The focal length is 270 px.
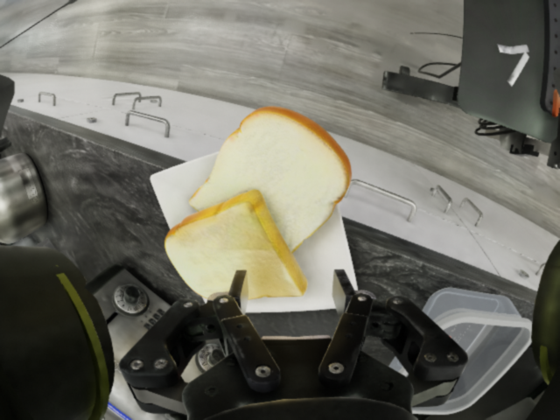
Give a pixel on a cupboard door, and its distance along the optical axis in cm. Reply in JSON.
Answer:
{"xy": [85, 95], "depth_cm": 62.5}

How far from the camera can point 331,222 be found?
0.228 m

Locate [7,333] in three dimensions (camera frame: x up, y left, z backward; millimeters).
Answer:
(-7, 16, -9)

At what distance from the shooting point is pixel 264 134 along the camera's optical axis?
0.189m

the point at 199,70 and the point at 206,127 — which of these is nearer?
the point at 206,127

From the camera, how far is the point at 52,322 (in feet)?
0.044

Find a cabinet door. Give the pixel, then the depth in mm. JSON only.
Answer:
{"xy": [471, 203], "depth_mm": 476}

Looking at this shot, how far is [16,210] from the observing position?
0.311m

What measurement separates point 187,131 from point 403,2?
38.10 inches

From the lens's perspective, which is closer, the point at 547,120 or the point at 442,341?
the point at 442,341

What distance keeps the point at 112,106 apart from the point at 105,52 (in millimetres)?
1075

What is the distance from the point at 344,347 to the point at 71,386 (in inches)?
3.78

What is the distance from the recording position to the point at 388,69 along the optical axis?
0.876m

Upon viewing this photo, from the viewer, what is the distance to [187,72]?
108.6cm

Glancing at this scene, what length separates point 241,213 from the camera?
0.210 m

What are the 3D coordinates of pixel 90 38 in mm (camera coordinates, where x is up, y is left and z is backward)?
(1067, 1176, -1130)

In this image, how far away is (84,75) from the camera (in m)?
1.241

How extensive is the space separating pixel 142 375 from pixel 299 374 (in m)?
0.058
